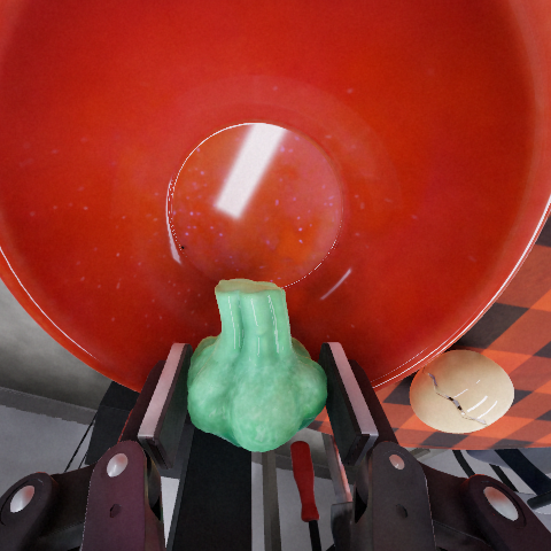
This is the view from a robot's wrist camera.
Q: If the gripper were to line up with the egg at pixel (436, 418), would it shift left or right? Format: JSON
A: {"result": "right"}
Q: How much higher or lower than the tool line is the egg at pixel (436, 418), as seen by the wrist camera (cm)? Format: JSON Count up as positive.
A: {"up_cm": -8.0}
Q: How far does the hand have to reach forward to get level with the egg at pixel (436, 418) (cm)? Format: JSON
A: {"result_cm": 0.9}
